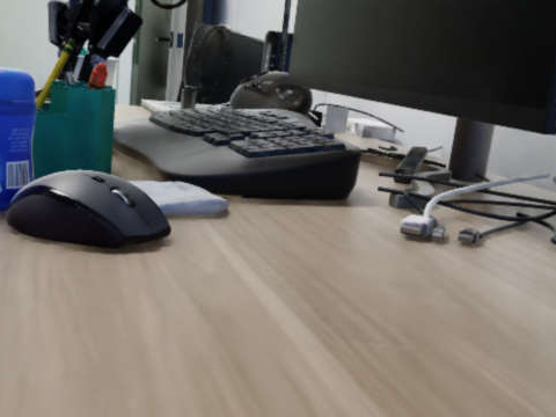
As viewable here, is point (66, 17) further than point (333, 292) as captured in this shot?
Yes

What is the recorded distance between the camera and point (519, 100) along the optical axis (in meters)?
0.570

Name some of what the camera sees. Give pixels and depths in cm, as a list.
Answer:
- black keyboard (219, 165): 66.2 cm
- yellow pencil (58, 71): 71.6 cm
- blue gum bottle (6, 143): 49.4 cm
- black cables (554, 239): 58.7 cm
- white cable (414, 222): 57.1 cm
- black mouse (110, 198): 45.3 cm

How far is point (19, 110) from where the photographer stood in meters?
0.493

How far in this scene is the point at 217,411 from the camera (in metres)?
0.256

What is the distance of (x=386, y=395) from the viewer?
285 millimetres

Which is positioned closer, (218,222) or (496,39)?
(218,222)

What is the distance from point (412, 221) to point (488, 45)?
0.571ft

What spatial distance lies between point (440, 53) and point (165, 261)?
39.4 centimetres

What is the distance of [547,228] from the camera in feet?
2.220

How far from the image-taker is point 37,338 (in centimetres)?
30.0

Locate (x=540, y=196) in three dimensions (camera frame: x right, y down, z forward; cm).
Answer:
(32.3, -1.5, 88.5)

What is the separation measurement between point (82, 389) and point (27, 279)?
131 mm

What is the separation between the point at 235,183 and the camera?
64.9 cm

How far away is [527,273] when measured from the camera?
501 mm

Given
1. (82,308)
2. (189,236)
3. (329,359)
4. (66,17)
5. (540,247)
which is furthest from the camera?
(66,17)

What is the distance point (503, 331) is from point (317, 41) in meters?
0.757

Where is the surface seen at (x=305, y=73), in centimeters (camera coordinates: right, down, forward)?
(4.2, -21.1, 111.1)
